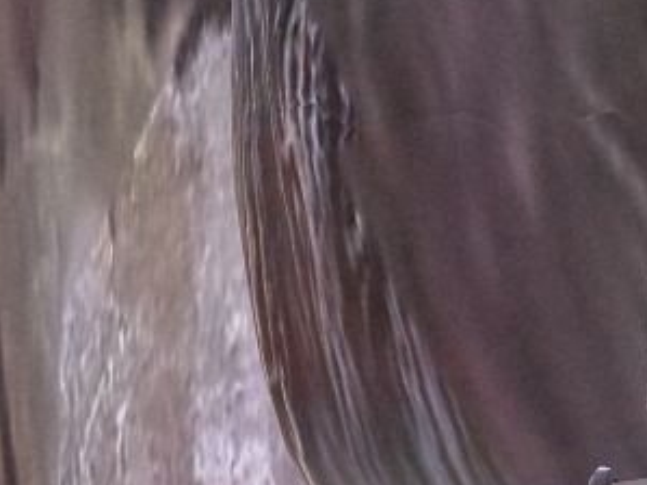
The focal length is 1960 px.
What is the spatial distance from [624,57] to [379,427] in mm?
145

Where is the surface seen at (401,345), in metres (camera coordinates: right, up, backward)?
(0.014, -0.019, -0.353)

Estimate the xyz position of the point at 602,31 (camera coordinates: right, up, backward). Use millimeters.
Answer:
(36, 27, -254)

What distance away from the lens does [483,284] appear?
12.20 inches

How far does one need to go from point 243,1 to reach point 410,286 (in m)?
0.106

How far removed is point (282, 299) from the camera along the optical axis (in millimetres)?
417

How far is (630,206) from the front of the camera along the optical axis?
0.257m

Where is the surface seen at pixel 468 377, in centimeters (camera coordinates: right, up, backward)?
(2.4, -2.3, -32.6)

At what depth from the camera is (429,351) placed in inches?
13.40

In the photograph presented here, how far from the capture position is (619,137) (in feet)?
0.839

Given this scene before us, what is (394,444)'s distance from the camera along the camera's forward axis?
0.373 metres

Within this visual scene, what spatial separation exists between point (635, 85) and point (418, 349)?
0.108m

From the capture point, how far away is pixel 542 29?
0.278m

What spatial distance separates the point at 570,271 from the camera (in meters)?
0.280

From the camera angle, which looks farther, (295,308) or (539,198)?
(295,308)

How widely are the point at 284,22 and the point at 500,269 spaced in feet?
0.331

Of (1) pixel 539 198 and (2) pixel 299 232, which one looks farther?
(2) pixel 299 232

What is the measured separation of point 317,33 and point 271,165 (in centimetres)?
4.6

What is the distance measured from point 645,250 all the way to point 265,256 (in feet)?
0.578

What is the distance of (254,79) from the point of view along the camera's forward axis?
417mm
